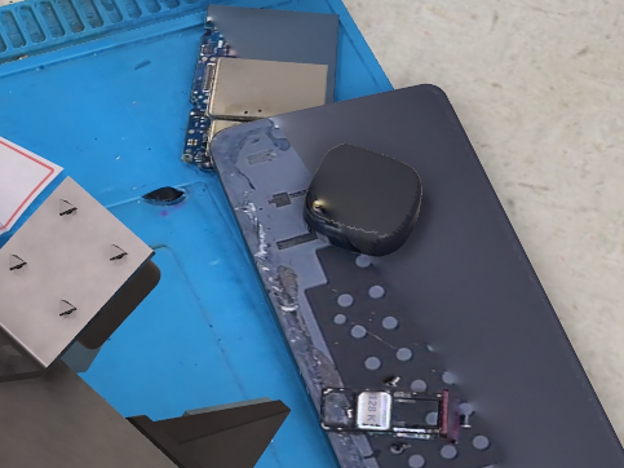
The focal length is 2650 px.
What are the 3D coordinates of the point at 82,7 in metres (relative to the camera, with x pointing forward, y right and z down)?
(0.836, -0.072, -0.071)

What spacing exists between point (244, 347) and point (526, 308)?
0.268 feet

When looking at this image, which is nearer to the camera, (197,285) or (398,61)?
(197,285)

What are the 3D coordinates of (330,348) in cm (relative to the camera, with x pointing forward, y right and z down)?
(74.8, 0.5, 3.2)

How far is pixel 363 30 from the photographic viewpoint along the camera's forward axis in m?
0.841

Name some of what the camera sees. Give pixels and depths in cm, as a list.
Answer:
- grey phone chassis (530, 457): 72.9 cm

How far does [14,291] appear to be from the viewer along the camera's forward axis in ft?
1.885

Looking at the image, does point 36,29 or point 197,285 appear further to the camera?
point 36,29

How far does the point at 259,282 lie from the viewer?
76.7cm

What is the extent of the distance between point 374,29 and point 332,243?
0.099 m

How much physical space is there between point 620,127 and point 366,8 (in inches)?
3.58

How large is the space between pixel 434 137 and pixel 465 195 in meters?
0.024

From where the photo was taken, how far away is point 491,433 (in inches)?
28.87

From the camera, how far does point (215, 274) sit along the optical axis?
2.532ft

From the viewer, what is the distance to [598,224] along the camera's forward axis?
0.797 m

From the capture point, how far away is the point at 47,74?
81.6 cm

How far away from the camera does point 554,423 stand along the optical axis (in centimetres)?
73.7
